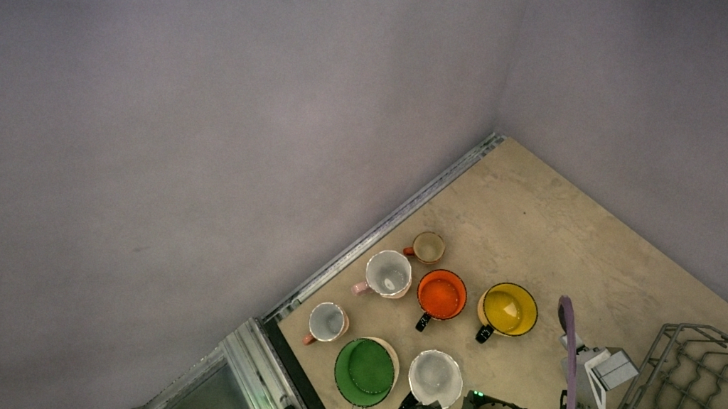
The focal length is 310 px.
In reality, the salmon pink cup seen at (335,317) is 7.4 cm wide.
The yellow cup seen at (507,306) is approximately 10.4 cm in width.
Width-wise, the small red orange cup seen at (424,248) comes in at 6.6 cm.
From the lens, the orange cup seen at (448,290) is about 64.2 cm away.
